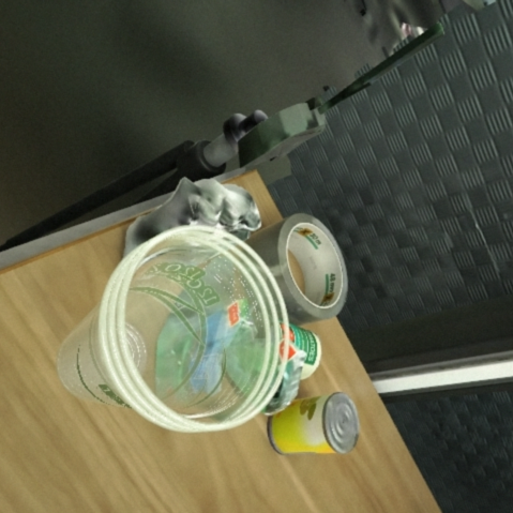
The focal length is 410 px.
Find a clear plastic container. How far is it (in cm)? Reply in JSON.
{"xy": [181, 362], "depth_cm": 25.2}
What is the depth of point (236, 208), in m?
0.288
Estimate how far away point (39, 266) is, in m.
0.252
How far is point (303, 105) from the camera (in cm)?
36.8
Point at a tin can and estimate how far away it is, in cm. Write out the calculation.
Location: (341, 432)
Edge pixels: (266, 424), (358, 422)
Size in pixels = √((358 - 266)² + (424 - 422)²) = 92 px
Real size ≈ 7.8 cm
Distance = focal length × real size / size in pixels = 410 × 7.8 / 92 = 34.8 cm
